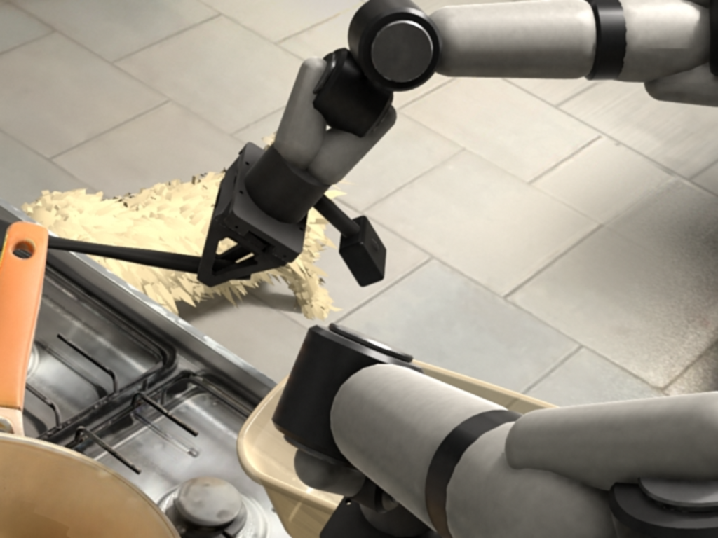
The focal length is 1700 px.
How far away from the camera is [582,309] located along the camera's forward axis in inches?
119.56

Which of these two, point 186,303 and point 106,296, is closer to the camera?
point 106,296

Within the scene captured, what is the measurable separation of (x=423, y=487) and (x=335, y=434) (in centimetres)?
10.1

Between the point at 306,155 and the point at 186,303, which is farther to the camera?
the point at 186,303

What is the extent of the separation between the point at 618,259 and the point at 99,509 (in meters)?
2.127

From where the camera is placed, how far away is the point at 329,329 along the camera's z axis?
861 millimetres

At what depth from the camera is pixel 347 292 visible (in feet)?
9.773

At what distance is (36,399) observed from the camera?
1368mm

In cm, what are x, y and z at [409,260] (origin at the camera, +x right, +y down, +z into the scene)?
(9.1, -1.6, 308.0)

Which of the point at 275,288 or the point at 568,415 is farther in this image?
the point at 275,288

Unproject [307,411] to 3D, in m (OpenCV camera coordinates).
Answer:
(-0.025, 0.070, 0.835)

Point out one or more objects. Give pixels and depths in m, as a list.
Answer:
- dark cooking utensil (101,251): 1.379 m

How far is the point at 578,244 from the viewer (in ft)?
10.484

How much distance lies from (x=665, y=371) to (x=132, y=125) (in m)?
1.132

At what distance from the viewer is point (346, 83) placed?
1283 millimetres

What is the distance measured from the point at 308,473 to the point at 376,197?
2387 millimetres

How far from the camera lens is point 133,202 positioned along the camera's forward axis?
2.642 m

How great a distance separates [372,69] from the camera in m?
1.256
